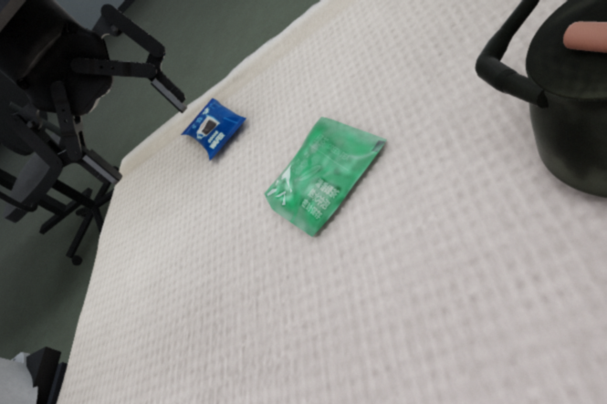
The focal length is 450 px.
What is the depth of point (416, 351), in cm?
25.2
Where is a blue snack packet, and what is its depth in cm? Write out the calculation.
Pixel: (215, 119)
Edge pixels: (199, 143), (229, 108)
Size in pixels = √((229 - 199)² + (143 - 108)²) = 46 px
Real size ≈ 5.4 cm
Distance = focal length · real size / size in pixels = 450 · 5.4 / 46 = 52.8 cm
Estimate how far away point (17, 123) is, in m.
0.393
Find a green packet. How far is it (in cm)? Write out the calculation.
Pixel: (297, 192)
Edge pixels: (287, 219), (354, 127)
Size in pixels = √((354 - 287)² + (219 - 127)²) = 114 px
Real size ≈ 9.4 cm
Distance = focal length · real size / size in pixels = 450 · 9.4 / 114 = 37.1 cm
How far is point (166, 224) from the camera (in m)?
0.524
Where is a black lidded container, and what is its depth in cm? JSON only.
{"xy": [584, 168], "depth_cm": 21.3}
